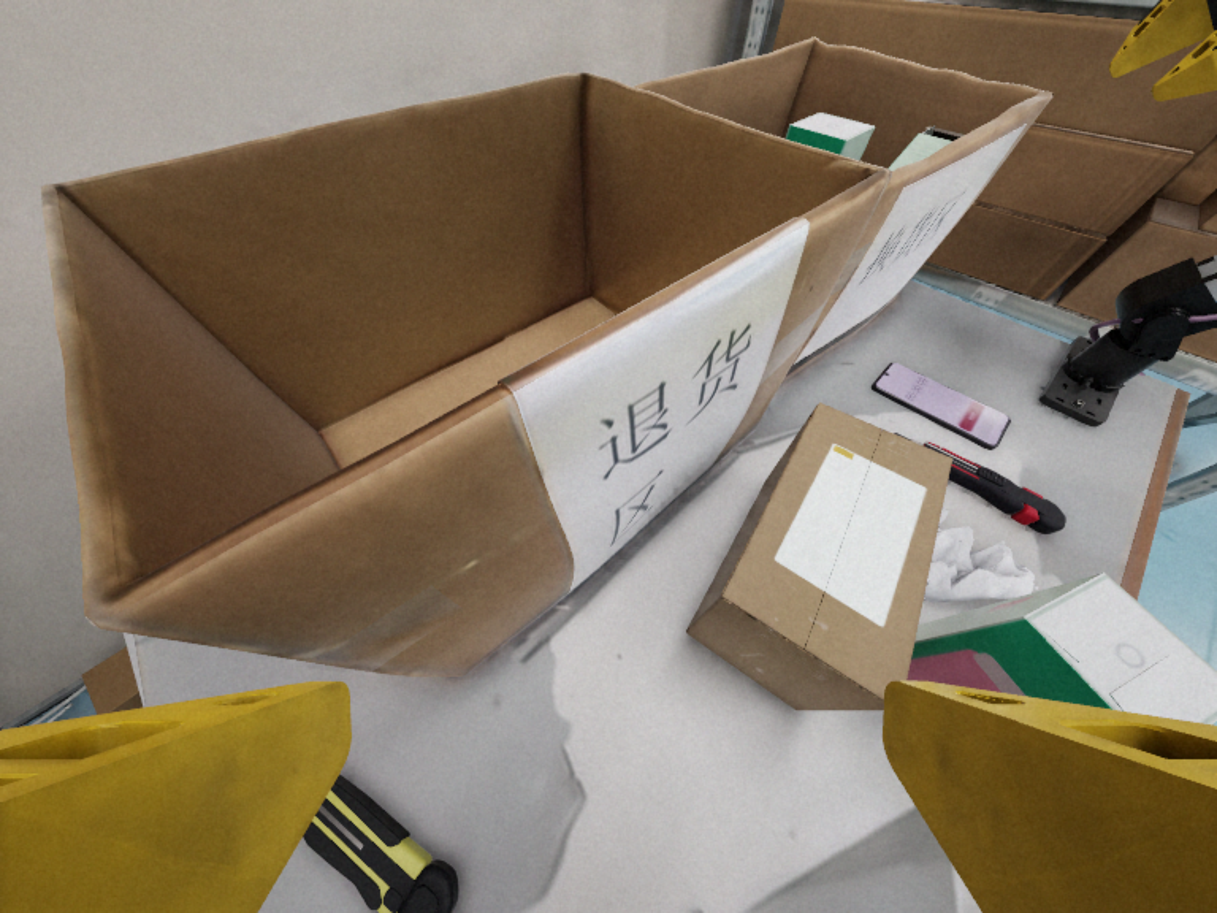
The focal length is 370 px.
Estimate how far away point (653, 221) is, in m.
0.449
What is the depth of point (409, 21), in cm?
64.4
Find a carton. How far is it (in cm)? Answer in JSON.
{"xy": [1011, 254], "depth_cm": 87.4}
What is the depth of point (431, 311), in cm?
47.6
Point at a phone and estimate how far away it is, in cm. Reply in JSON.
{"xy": [904, 390], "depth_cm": 53.5}
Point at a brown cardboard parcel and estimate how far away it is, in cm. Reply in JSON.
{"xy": [851, 568], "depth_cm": 25.7}
